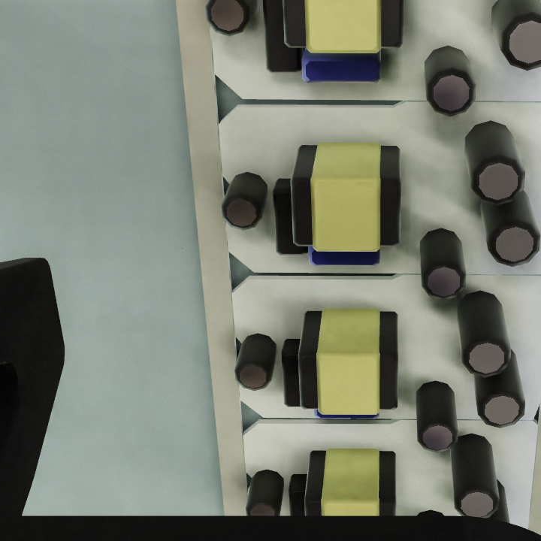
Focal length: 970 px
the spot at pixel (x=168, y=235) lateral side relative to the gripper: left
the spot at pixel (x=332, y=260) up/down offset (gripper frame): down by 1 centimetre
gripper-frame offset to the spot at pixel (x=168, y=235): left by 3 centimetres, down by 1 centimetre, forward by 4 centimetres
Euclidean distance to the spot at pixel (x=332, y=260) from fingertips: 4 centimetres
